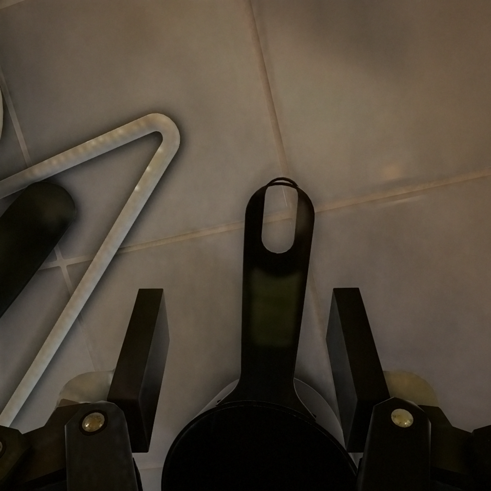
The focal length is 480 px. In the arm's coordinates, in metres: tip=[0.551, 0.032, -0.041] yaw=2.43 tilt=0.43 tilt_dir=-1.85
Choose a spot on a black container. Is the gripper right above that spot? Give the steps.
Black container: pixel (234, 450)
Going straight down, the gripper lands at: (259, 284)
Offset right in the image ≈ -0.017 m
Offset up in the image ≈ -0.097 m
Image right, in the arm's axes = (cos(yaw), sin(yaw)) = (cos(2.43), sin(2.43)) = (-0.757, 0.653)
Image up, in the arm's axes = (-sin(yaw), cos(yaw)) = (-0.653, -0.757)
Move = offset right × image right + offset up × image up = -0.017 × (-0.757, 0.653) + (-0.097) × (-0.653, -0.757) = (0.076, 0.062) m
Goal = tip + move = (0.551, 0.032) + (0.076, 0.062) = (0.627, 0.094) m
Distance to move = √(0.076² + 0.062²) = 0.098 m
Lined up (within 0.02 m)? 0.098 ≥ 0.02, so no
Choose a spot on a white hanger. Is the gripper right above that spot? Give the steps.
White hanger: pixel (88, 152)
Going straight down, the gripper lands at: (259, 284)
Offset right in the image ≈ -0.079 m
Offset up in the image ≈ 0.043 m
Image right, in the arm's axes = (cos(yaw), sin(yaw)) = (cos(2.43), sin(2.43)) = (-0.757, 0.653)
Image up, in the arm's axes = (-sin(yaw), cos(yaw)) = (-0.653, -0.757)
Move = offset right × image right + offset up × image up = -0.079 × (-0.757, 0.653) + 0.043 × (-0.653, -0.757) = (0.032, -0.084) m
Goal = tip + move = (0.551, 0.032) + (0.032, -0.084) = (0.583, -0.052) m
Distance to move = √(0.032² + (-0.084)²) = 0.090 m
Lined up (within 0.02 m)? 0.090 ≥ 0.02, so no
